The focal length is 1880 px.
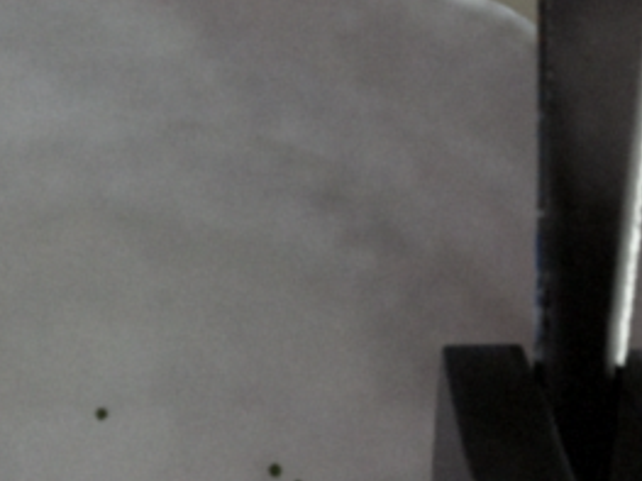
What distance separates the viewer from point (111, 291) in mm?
243

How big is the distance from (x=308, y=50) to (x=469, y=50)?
0.02m

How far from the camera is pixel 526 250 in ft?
0.76

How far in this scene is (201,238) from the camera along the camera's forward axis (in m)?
0.24

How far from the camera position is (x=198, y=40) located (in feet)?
0.73

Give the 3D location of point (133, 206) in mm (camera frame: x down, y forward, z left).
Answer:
(-4, 239, 24)

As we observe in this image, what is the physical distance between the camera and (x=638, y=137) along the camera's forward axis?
0.15 meters

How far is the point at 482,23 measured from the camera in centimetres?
19.9

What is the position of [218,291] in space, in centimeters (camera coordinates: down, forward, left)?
(0.7, 24.3, 1.3)

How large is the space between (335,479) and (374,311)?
23 millimetres

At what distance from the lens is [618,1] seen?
0.15m

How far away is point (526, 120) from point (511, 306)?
0.102ft

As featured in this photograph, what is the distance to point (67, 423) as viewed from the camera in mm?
246

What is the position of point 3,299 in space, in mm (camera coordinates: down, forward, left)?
(8, 242, 41)

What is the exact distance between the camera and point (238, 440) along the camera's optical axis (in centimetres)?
24.7
